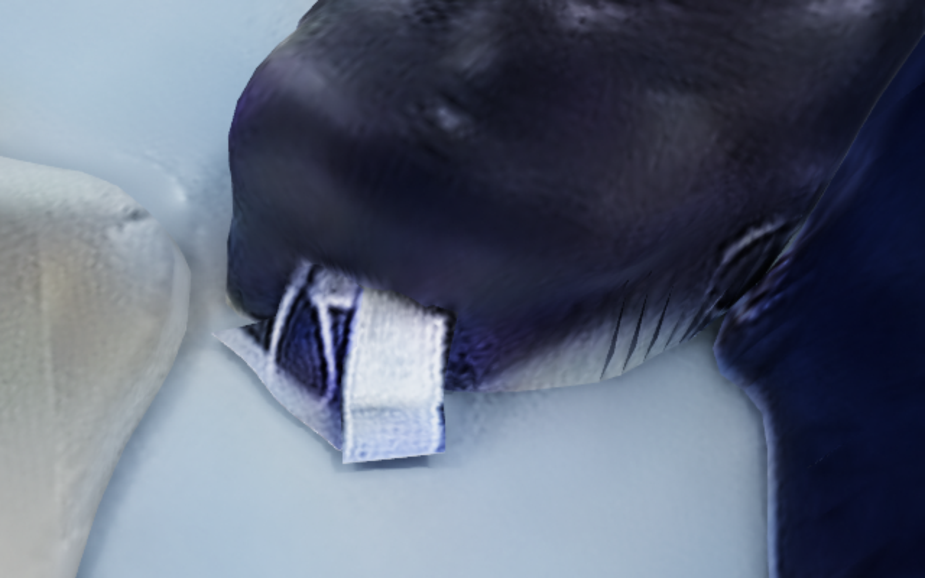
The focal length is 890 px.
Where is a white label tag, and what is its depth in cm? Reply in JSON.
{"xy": [373, 377], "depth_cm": 36.0}
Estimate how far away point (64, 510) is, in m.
0.329
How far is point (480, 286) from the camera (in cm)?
36.1
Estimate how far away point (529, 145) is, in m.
0.363
